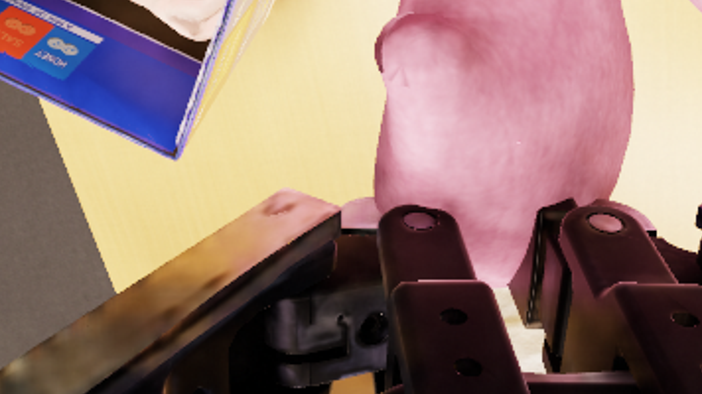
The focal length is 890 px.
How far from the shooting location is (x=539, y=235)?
14.1 cm

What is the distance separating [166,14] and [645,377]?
0.51 metres

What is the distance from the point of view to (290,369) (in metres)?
0.13

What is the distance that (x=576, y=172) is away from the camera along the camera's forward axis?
14.1 cm

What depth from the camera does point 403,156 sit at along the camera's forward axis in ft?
0.42

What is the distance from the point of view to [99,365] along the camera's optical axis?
0.305ft

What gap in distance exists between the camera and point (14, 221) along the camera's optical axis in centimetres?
195.9

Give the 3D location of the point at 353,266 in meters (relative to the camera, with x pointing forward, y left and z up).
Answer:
(0.129, 0.000, -0.010)

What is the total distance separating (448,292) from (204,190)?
733 millimetres

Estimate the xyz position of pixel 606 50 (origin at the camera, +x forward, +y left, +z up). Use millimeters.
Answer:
(142, -41, 24)

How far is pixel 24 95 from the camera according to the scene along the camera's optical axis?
1755 millimetres

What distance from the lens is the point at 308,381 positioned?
5.07 inches

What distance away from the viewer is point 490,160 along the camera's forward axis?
5.02 inches

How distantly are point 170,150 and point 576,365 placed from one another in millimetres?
419

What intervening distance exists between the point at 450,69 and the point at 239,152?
0.68 m

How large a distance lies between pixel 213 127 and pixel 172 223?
0.411ft

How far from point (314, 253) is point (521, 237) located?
39 mm

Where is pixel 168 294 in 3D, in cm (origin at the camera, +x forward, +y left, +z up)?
(10.4, 2.1, -1.1)
